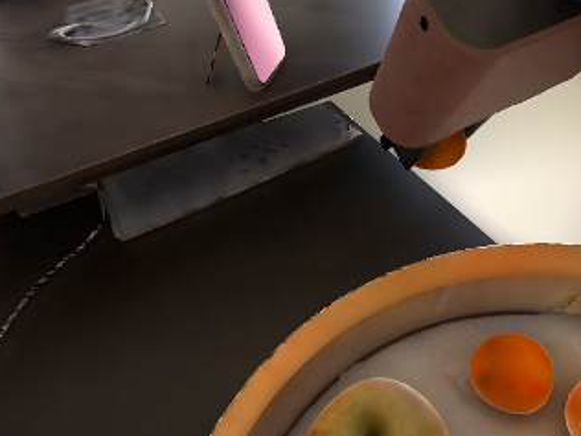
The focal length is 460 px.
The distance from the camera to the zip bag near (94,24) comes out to 626 mm.
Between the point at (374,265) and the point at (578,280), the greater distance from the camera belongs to the point at (374,265).
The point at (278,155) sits 543 mm from the camera.
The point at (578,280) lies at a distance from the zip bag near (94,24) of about 614 mm.
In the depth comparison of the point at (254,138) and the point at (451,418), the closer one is the point at (451,418).
